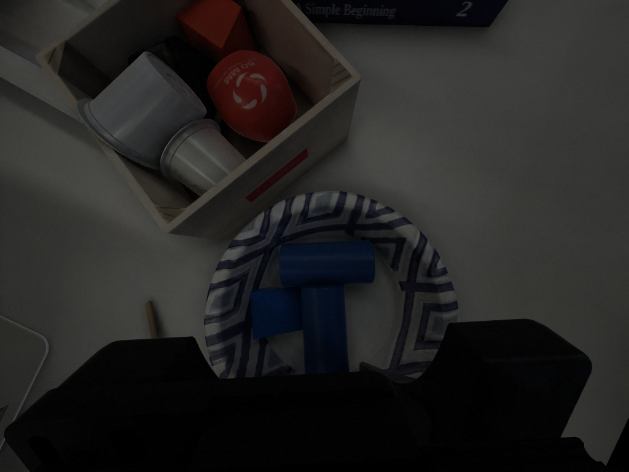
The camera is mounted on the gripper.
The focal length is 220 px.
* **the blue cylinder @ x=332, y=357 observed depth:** 13.4 centimeters
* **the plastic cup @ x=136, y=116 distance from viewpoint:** 11.6 centimeters
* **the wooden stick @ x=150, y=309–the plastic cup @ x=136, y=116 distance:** 13.1 centimeters
